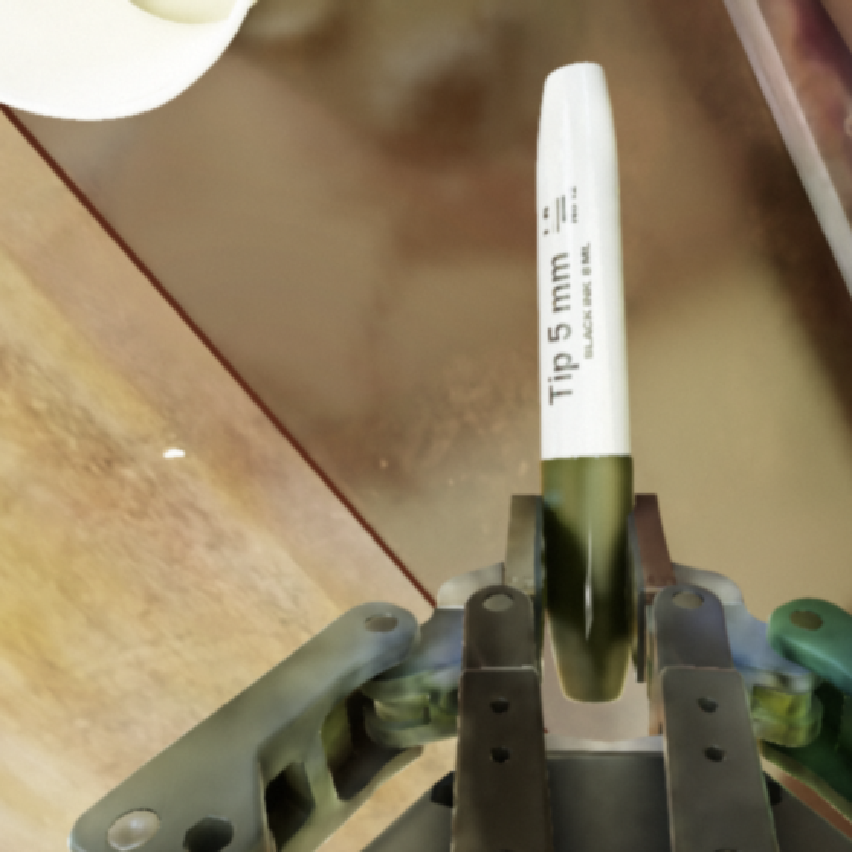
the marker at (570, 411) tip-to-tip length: 8.5 centimeters
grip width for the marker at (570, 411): 1.9 centimeters
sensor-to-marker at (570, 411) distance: 18.6 centimeters
